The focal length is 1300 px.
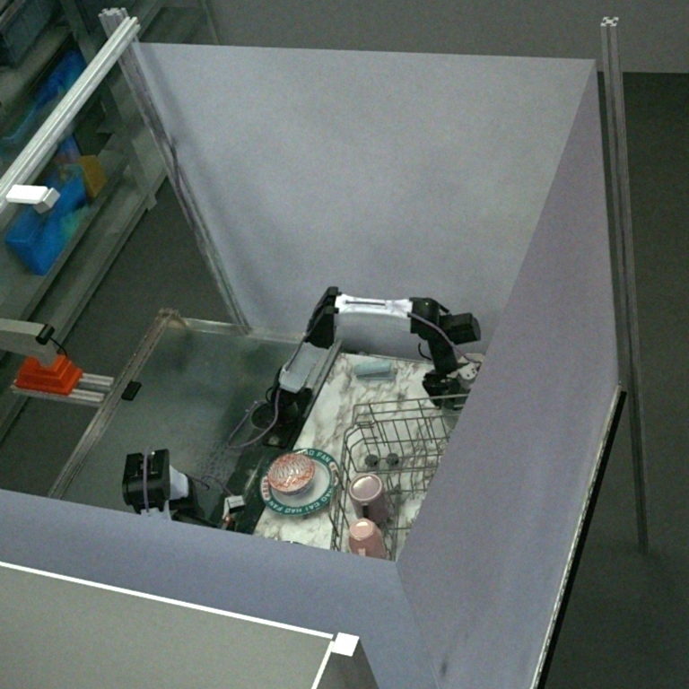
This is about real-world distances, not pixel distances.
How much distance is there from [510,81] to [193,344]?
1323 millimetres

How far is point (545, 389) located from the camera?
2.504 meters

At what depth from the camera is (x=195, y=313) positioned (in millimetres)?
4913

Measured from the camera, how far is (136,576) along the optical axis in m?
2.212

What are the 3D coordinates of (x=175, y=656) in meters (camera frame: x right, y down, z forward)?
(-0.266, 0.491, 2.044)

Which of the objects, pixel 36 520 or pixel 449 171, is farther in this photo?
pixel 449 171

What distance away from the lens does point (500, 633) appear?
95.45 inches

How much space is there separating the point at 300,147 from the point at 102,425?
0.974 meters

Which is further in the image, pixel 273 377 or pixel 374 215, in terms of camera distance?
pixel 273 377

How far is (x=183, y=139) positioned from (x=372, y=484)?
973 mm

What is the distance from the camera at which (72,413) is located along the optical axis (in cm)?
468.3

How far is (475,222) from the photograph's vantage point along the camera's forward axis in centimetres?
304.8

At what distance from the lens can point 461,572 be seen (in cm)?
215.9

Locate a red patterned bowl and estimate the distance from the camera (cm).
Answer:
[289,468], 321.5 cm

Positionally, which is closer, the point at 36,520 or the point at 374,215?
the point at 36,520

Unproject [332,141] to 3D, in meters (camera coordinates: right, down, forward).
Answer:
(-0.028, -0.475, 3.032)

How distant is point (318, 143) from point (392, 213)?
247mm

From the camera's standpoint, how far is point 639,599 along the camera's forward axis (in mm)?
3680

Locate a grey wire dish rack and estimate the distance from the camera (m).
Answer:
[396,490], 3.077 m
